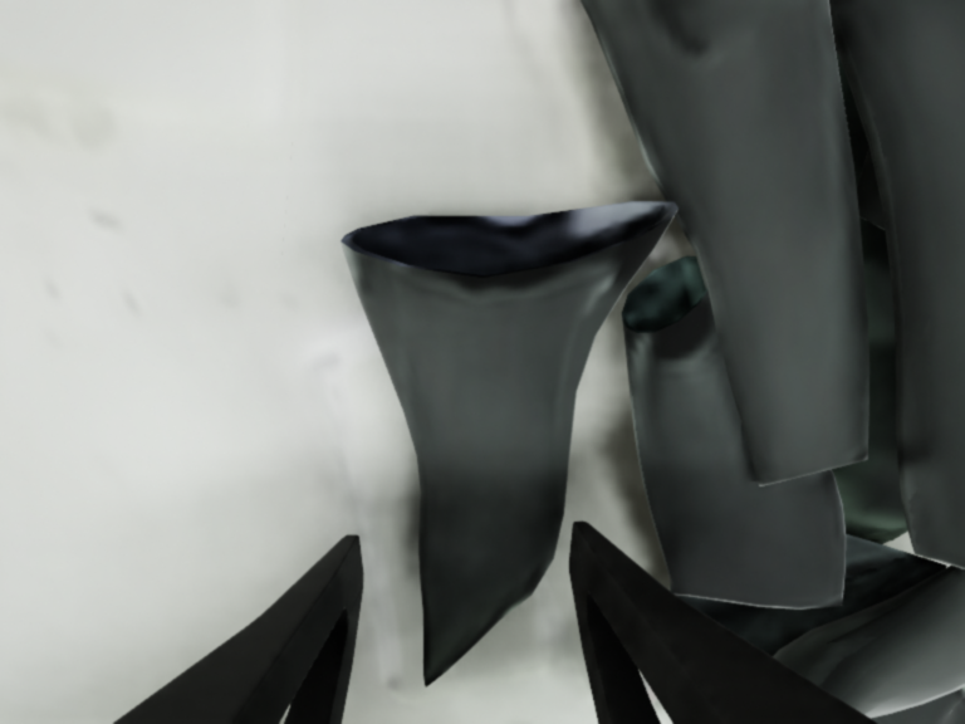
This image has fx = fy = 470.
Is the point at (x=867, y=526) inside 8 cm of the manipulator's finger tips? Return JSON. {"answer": false}
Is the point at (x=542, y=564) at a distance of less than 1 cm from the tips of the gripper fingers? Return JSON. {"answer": false}
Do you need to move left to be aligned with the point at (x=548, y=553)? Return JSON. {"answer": false}
